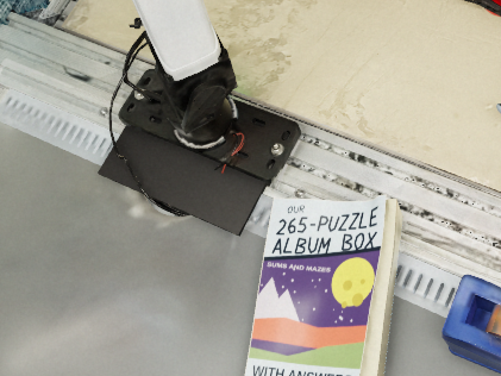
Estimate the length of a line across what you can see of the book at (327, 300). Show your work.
Real size ≈ 12.9 cm
Edges: (258, 291), (391, 309)
Size in the image = √((391 - 258)² + (309 - 291)²) = 134 px
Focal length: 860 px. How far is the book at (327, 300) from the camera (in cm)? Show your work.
Depth = focal length · real size / size in the image = 860 · 12.9 / 134 = 82.8 cm
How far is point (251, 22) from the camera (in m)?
0.99
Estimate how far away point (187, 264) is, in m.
0.88
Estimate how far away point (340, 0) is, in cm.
98.2
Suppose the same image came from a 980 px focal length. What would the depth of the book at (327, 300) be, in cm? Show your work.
Depth = focal length · real size / size in the image = 980 · 12.9 / 134 = 94.3 cm
